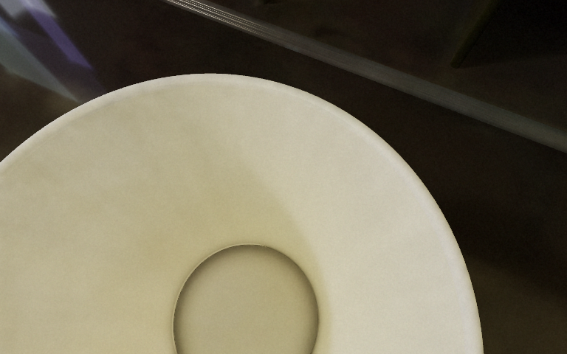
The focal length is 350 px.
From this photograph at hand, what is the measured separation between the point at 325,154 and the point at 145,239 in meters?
0.066

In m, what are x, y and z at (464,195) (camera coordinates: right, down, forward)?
(0.090, 0.009, 0.176)

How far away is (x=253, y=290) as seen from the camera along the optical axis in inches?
5.95

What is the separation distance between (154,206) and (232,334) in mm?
72

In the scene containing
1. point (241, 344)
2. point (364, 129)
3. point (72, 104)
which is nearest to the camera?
point (364, 129)

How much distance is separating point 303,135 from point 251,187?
0.037 m

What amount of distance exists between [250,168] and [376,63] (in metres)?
0.135

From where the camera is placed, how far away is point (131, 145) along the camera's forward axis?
0.259 feet

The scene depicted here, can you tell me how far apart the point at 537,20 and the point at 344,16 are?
4.53 inches

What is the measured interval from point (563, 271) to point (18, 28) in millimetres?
328

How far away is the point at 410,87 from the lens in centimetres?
19.7

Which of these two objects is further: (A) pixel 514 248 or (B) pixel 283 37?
(B) pixel 283 37

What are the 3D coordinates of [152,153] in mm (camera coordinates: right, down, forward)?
(-31, -6, 85)

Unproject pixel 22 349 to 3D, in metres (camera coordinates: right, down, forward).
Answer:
(-0.053, 0.035, 0.071)

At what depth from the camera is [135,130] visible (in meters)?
0.076

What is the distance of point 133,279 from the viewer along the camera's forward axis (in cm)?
11.2

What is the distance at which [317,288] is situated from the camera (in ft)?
0.468

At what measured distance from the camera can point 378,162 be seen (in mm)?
66

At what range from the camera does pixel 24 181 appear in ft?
0.216

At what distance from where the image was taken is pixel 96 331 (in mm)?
95

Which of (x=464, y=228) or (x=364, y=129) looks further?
(x=464, y=228)

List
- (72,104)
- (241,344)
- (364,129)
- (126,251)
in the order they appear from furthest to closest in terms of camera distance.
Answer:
(72,104) → (241,344) → (126,251) → (364,129)

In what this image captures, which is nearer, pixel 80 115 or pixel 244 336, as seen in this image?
pixel 80 115
